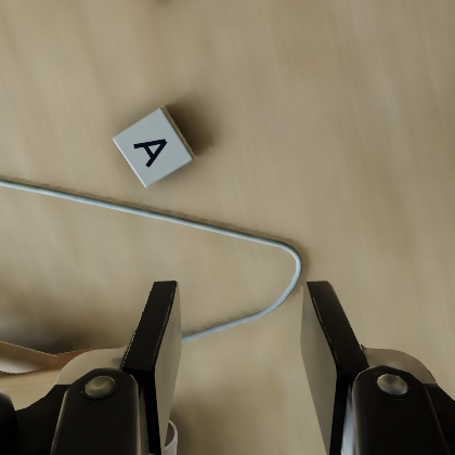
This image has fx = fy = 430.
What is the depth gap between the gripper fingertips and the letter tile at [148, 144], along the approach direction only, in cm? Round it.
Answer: About 3 cm.
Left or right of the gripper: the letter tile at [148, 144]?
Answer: I'd say left.
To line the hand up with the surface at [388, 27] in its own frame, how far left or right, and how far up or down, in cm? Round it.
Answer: Go 5 cm to the right and 7 cm up.
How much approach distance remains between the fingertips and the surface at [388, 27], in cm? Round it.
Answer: It's 4 cm.
